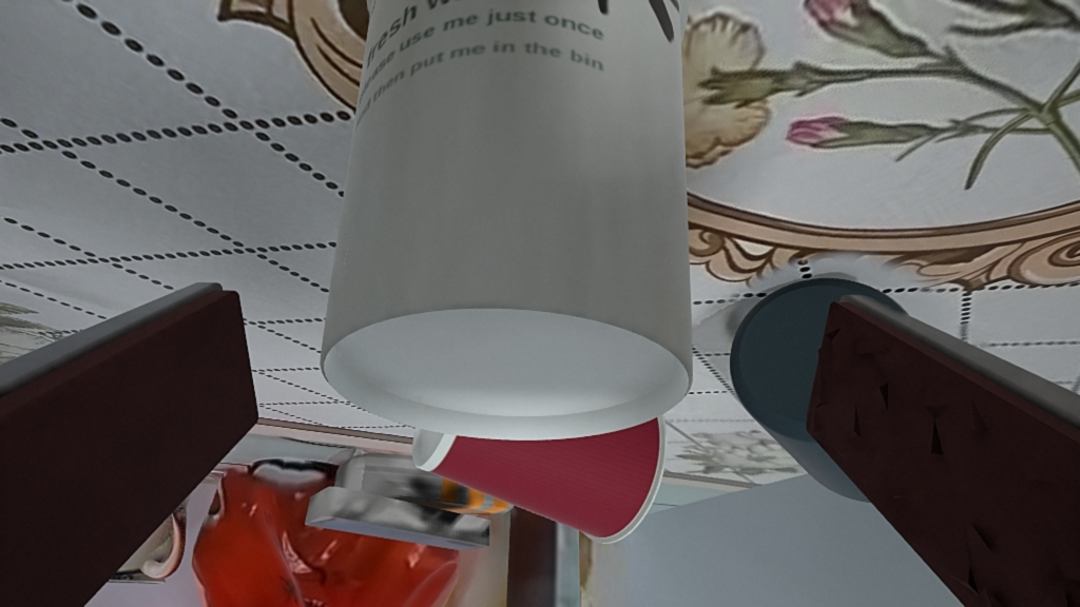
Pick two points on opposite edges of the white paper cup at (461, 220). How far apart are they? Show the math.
True span ≈ 4.7 cm
Edges: (339, 220), (687, 220)
Span in pixels = 687 - 339 = 348 px
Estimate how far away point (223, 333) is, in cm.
7.2
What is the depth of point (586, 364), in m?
0.08
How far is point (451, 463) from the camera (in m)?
0.24
